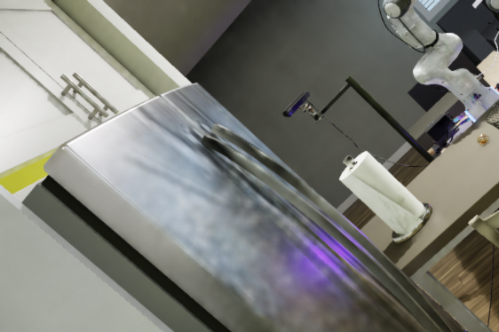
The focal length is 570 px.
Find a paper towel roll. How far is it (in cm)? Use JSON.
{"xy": [371, 177], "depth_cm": 194.1}
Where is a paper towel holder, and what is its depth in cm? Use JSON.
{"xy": [397, 240], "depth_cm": 200.2}
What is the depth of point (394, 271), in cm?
134.3
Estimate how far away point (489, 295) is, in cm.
307.5
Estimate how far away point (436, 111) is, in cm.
306.1
